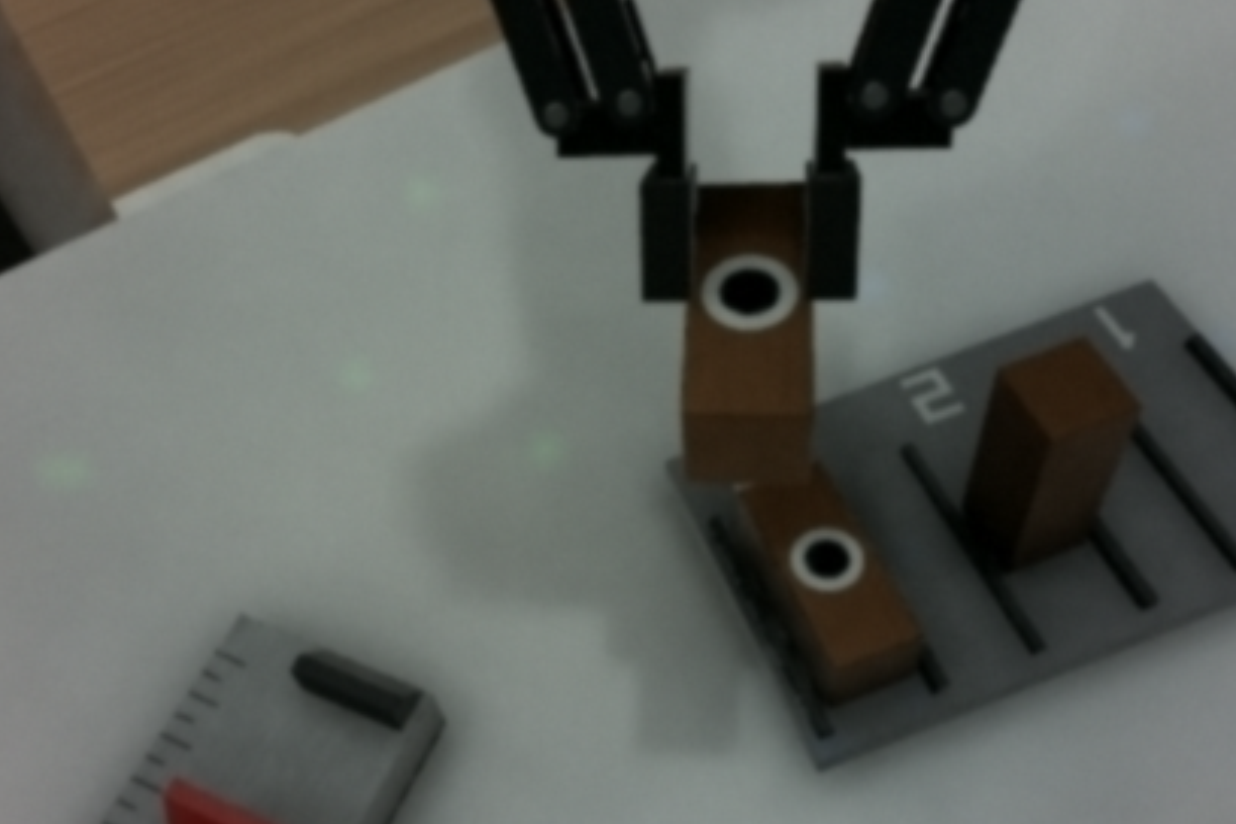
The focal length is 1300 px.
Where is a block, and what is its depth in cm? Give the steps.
Pixel: (755, 259)
Edge pixels: (748, 181), (748, 483)
Size in pixels = 483 - 181 = 302 px
Real size ~ 4.8 cm
Depth = focal length * real size / size in pixels = 1300 * 4.8 / 302 = 20.7 cm
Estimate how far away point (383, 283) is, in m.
0.34
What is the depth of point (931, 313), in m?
0.32
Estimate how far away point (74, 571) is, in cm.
30.5
